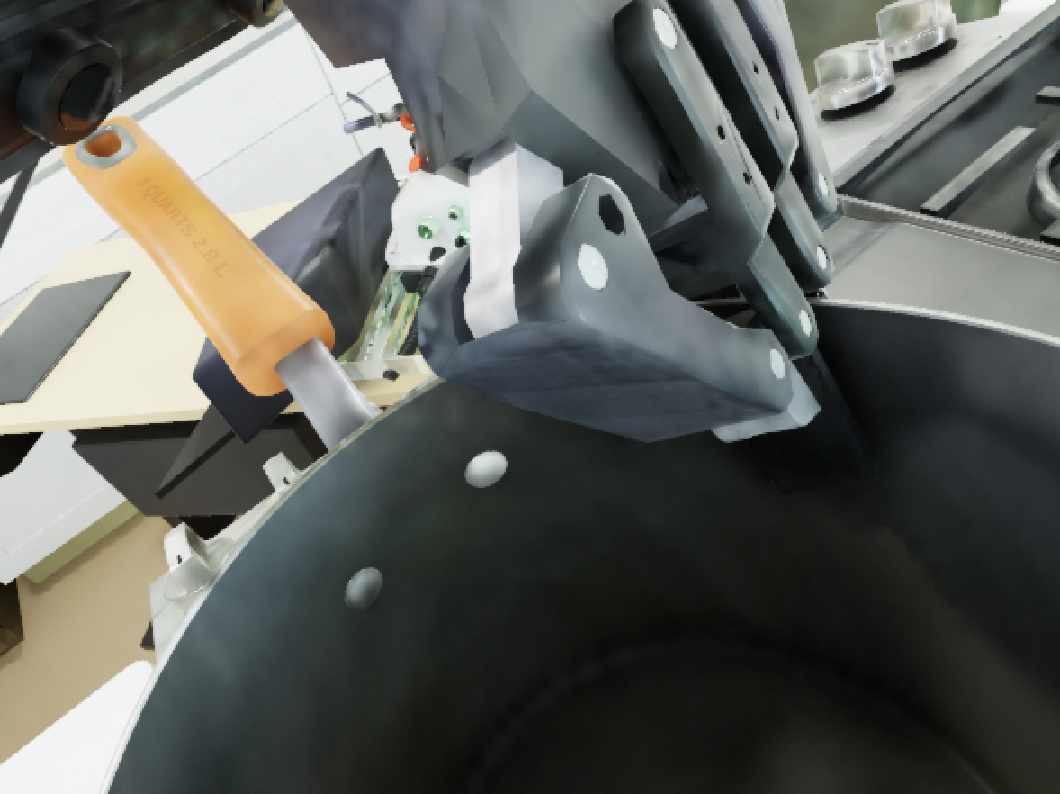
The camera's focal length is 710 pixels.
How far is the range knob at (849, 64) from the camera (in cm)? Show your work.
True size ≈ 4.5 cm
Opposite edges: (844, 45), (860, 101)
Size in the image = √((860 − 844)² + (101 − 45)²) = 58 px
Distance = focal length × true size / size in the image = 710 × 4.5 / 58 = 55.1 cm
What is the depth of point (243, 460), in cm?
103.3
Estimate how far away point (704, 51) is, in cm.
12.1
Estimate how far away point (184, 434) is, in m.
1.03
